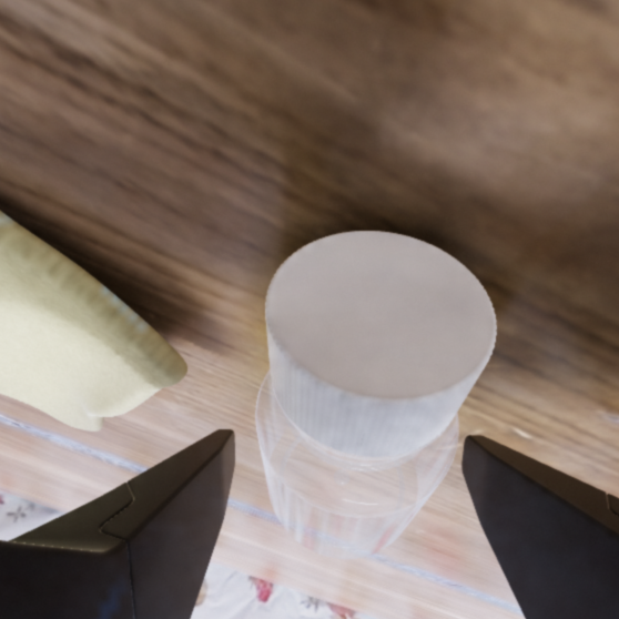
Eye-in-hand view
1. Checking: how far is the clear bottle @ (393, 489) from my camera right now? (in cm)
Close to 7.7 cm.
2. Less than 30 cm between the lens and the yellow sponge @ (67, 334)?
Yep
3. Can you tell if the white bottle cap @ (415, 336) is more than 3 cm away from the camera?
Yep
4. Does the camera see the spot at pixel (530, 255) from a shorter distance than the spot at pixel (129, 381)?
Yep
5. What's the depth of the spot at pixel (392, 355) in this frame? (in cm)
It's about 6.0 cm away.
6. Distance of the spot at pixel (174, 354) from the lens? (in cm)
Looks like 11.2 cm.
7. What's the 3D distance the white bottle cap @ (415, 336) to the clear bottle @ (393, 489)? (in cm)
It comes to 3.4 cm.
